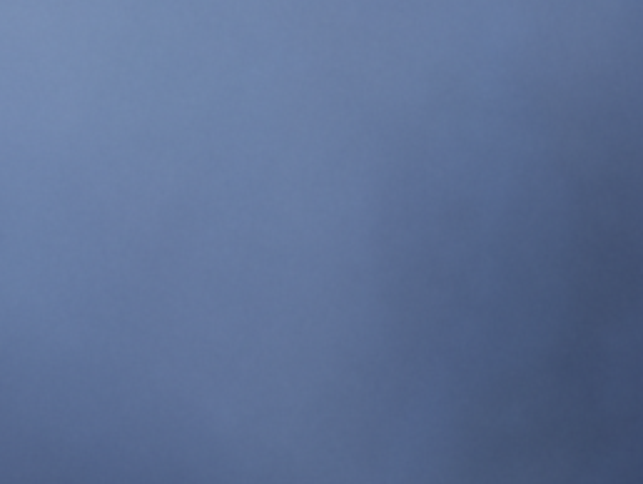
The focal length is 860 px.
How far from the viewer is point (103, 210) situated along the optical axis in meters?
0.028

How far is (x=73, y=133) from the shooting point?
0.028 meters

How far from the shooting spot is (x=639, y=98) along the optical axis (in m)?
0.027

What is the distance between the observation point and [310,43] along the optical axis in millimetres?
27

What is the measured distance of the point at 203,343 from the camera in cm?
2.8

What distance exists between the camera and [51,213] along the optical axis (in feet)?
0.093

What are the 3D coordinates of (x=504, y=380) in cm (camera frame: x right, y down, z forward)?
(0.6, 0.4, 2.8)

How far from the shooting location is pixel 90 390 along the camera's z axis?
0.029 m

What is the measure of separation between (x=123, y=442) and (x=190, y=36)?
1.3 centimetres

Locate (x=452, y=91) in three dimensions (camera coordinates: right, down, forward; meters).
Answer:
(0.004, -0.005, 0.027)

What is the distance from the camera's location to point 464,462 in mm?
29

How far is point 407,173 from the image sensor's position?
0.087ft

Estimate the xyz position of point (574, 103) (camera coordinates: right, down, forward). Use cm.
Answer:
(0.8, -0.4, 2.7)
